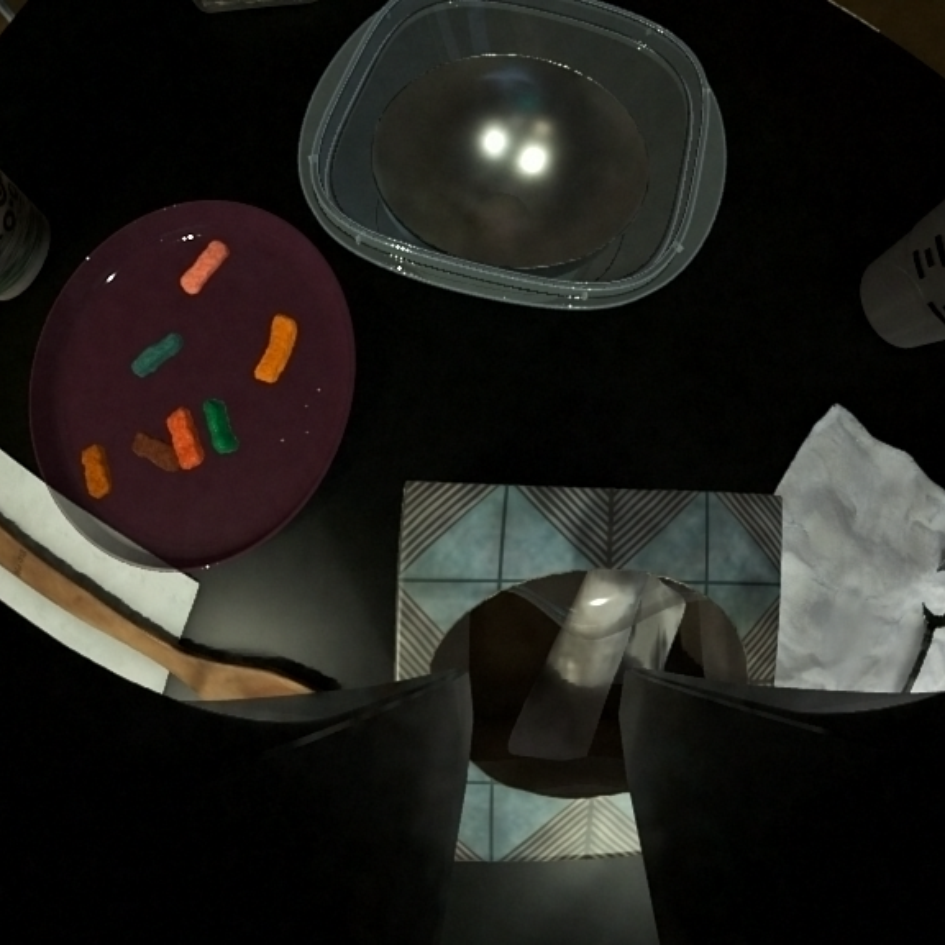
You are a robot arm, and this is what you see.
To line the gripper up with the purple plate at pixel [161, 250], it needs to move 0.204 metres left.
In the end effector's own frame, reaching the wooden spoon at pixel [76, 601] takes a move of 0.239 metres left, 0.099 metres down and 0.124 metres forward.
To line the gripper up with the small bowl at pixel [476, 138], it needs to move 0.032 metres left.
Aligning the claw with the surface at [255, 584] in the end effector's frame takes 0.139 metres left and 0.099 metres down.
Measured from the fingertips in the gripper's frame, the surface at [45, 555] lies 0.268 metres left, 0.083 metres down and 0.140 metres forward.
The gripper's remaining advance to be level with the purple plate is 0.232 metres.
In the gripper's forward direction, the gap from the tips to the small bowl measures 0.262 metres.
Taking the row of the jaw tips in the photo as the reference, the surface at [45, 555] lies above it.
